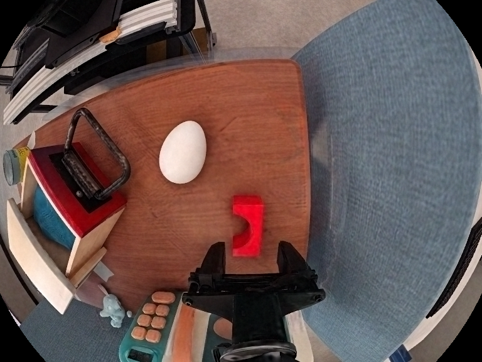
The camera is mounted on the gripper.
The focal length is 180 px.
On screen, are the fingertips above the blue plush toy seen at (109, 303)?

Yes.

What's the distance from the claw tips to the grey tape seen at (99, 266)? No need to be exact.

About 0.27 m.

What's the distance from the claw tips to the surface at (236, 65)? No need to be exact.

About 0.19 m.

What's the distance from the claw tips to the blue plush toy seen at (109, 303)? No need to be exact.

About 0.29 m.

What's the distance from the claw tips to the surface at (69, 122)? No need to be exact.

About 0.29 m.

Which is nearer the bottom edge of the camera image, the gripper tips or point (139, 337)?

Point (139, 337).

